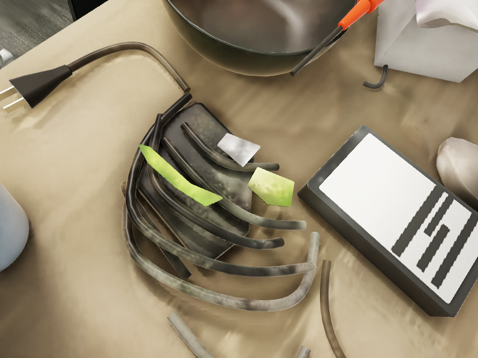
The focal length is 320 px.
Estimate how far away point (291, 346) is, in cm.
21.7
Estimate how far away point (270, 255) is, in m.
0.24
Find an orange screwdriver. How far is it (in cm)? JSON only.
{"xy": [366, 6], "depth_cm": 25.5}
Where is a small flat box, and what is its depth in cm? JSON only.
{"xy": [410, 219], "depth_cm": 24.5}
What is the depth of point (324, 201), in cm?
23.8
